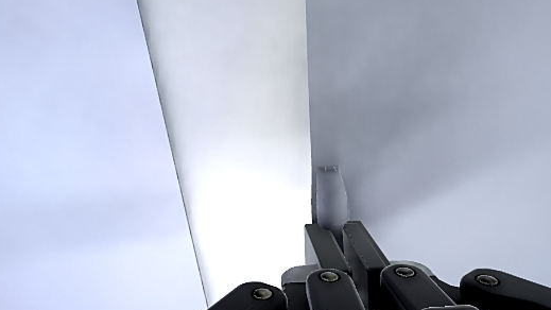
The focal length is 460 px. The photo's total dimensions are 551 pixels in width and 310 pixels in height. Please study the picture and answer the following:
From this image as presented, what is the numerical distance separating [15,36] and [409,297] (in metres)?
0.185

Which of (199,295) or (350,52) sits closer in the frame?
(350,52)

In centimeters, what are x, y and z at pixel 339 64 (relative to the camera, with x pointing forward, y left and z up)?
(16.4, -2.2, 3.2)

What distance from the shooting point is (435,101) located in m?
0.181

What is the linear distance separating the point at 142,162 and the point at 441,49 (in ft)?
0.440

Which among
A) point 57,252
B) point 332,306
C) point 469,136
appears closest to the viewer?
point 332,306

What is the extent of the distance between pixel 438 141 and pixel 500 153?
0.100 ft

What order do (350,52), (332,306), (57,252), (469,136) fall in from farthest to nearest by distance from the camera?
(57,252)
(469,136)
(350,52)
(332,306)

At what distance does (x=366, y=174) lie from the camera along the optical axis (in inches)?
6.92

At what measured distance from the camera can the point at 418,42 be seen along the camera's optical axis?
0.173m

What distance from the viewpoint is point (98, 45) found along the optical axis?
0.193m

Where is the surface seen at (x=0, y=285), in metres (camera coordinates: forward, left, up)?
(0.214, 0.134, -0.064)

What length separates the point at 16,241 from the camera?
0.210m

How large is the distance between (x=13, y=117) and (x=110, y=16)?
6.5cm

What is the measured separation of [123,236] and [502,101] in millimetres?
175

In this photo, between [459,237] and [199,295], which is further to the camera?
[199,295]

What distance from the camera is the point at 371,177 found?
0.581 feet

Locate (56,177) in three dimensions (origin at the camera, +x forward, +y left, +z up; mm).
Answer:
(205, 102, -11)

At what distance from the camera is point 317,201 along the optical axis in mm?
168

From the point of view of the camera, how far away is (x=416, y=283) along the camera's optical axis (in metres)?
0.120

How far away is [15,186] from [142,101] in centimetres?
7.3

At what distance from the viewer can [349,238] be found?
154 millimetres

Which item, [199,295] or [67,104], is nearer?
[67,104]
